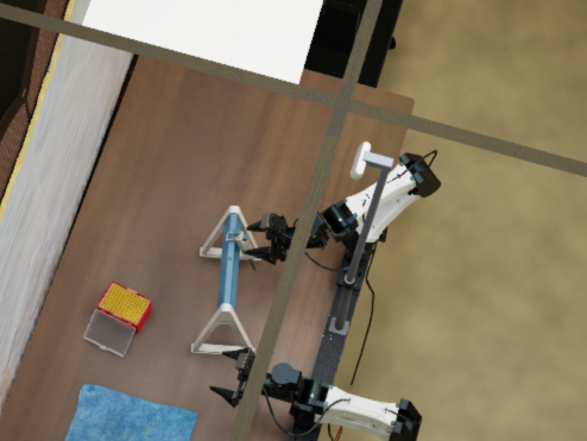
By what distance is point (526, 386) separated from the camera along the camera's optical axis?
5.404m

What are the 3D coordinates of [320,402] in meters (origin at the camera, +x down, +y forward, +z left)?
(0.448, 4.298, -0.066)

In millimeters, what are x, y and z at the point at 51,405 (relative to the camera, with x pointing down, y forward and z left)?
(477, 4491, 623)

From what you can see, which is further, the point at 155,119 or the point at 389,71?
the point at 389,71

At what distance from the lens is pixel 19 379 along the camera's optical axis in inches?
177.88

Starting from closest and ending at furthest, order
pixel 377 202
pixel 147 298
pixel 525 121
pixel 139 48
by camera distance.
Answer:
pixel 139 48, pixel 377 202, pixel 147 298, pixel 525 121

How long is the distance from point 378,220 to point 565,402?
1192 millimetres

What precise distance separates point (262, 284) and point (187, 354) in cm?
28.6

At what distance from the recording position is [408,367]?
540.8cm

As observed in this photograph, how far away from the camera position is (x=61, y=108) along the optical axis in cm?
435.8

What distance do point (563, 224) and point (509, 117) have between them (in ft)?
1.406

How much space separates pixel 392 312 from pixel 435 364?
21.7cm

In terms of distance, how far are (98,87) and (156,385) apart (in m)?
0.830

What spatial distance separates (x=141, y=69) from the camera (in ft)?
16.326

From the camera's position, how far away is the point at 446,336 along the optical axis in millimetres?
5465

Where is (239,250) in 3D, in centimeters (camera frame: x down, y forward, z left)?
(7.6, 448.8, 13.9)

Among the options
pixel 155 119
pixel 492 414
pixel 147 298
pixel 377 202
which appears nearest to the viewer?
pixel 377 202

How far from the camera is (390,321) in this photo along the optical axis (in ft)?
17.969

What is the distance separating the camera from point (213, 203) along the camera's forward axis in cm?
479.2

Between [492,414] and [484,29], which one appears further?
[484,29]

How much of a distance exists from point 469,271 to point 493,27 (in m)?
0.945

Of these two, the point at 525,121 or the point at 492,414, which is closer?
the point at 492,414

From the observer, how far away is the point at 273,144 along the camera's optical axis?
16.046 feet
